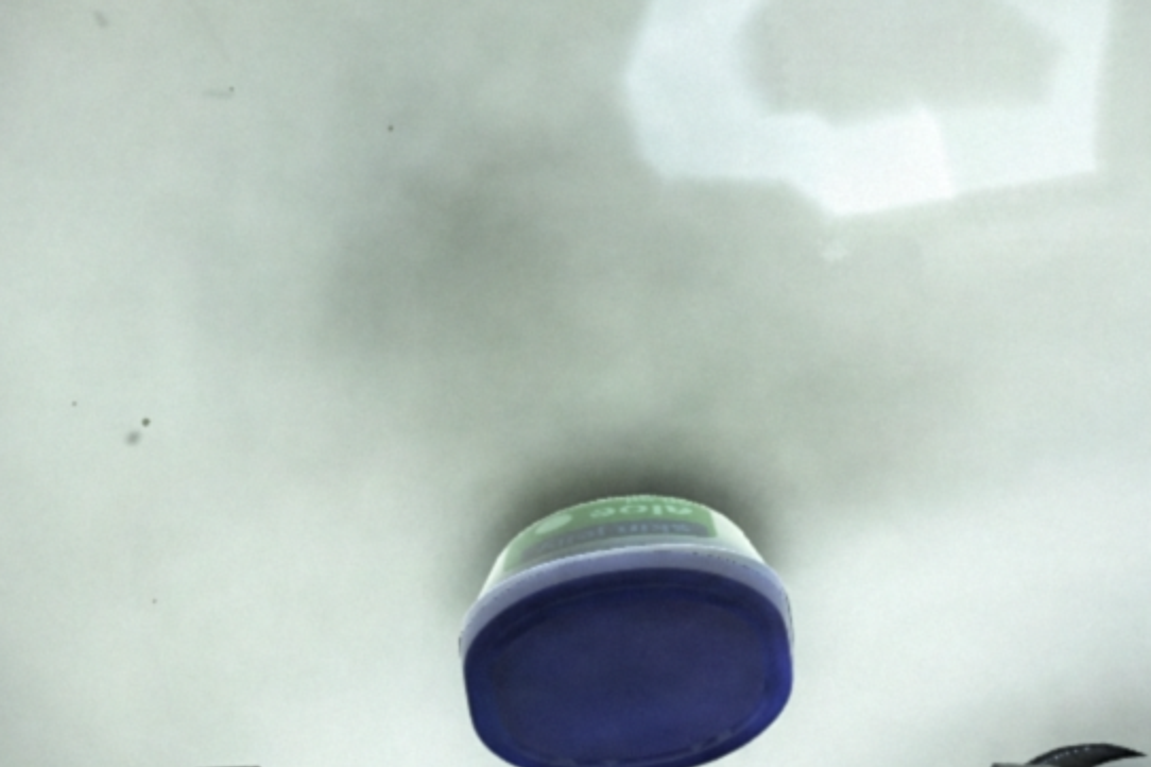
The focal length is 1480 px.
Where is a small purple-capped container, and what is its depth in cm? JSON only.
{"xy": [657, 591], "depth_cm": 23.5}
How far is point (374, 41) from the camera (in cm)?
27.2
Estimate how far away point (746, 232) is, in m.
0.283
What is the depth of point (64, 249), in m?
0.261
